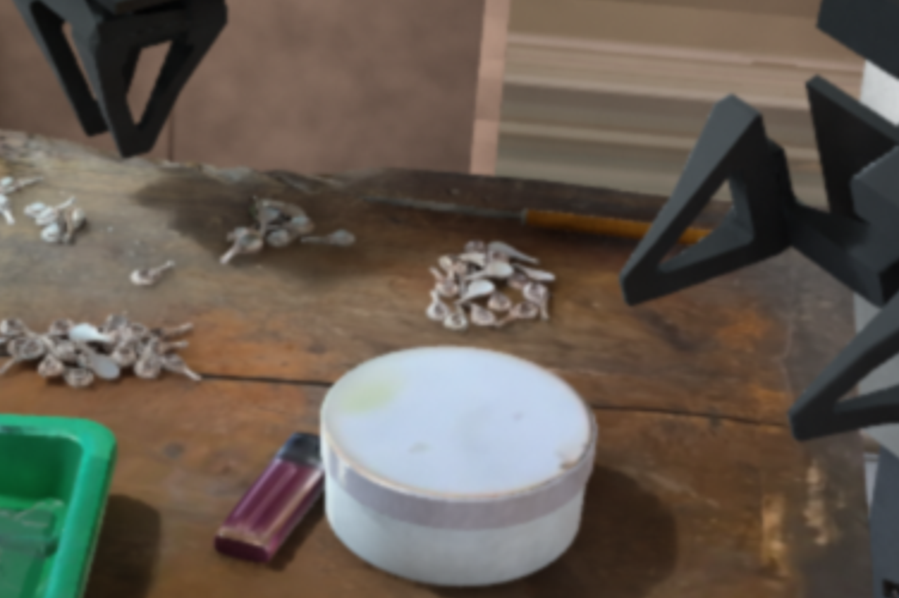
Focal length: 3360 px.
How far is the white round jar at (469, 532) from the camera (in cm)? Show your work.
Physical size ≈ 9.3 cm
Edge pixels: (330, 524), (573, 539)
Size in pixels = √((573 - 330)² + (539 - 524)²) = 243 px
Distance from the camera = focal length × physical size / size in pixels = 3360 × 9.3 / 243 = 128.6 cm
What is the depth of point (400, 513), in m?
1.246
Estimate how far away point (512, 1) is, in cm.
268.8
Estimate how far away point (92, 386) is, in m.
1.365
